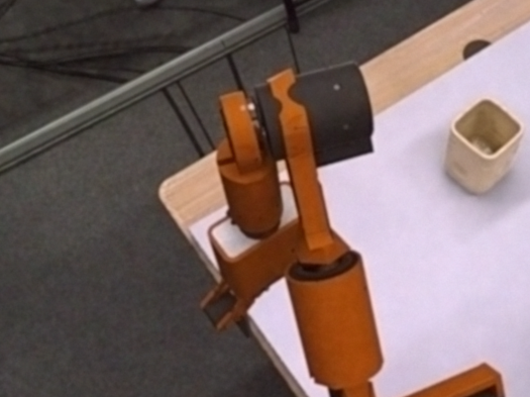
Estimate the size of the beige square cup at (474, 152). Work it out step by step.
Actual size ~ 12.5 cm
Edges: (453, 177), (509, 111)
Size in the image = sqrt((509 - 453)**2 + (177 - 111)**2) = 87 px
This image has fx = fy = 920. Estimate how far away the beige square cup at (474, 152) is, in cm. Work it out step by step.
Distance from the camera = focal length * actual size / size in the image = 920 * 12.5 / 87 = 132.2 cm
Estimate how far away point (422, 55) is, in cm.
147.6
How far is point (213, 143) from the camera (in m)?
2.124
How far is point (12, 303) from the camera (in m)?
1.974
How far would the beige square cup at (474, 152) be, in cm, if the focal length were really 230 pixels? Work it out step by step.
Distance from the camera = focal length * actual size / size in the image = 230 * 12.5 / 87 = 33.0 cm
